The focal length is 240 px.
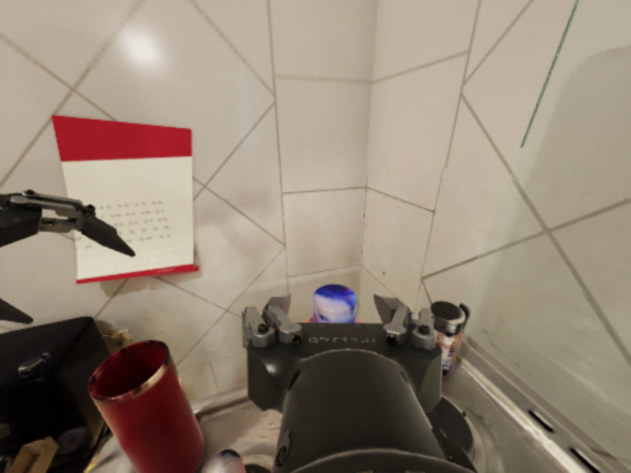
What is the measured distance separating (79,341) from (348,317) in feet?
2.73

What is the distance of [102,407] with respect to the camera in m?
0.18

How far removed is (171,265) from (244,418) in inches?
23.40

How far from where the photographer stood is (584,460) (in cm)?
25.2

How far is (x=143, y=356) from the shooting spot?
23.0cm

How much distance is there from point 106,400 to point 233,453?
0.338 ft

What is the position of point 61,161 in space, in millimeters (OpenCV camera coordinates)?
(-628, -184, 580)

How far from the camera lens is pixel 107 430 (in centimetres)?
68.0

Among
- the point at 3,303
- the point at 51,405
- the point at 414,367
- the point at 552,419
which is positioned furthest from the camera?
the point at 51,405

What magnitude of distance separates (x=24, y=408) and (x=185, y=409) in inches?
25.80

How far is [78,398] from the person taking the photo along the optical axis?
1.988 ft

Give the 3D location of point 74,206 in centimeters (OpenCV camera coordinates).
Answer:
(-26.6, -3.3, 25.9)

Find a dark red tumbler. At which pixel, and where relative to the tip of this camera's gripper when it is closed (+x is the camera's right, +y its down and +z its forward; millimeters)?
(142, 409), offset (-156, 84, -39)

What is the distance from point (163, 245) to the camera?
2.387 ft

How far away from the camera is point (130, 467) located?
25.1 cm

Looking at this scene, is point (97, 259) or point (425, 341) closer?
point (425, 341)

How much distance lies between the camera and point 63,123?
1.826 feet

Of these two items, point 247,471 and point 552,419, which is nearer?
point 247,471
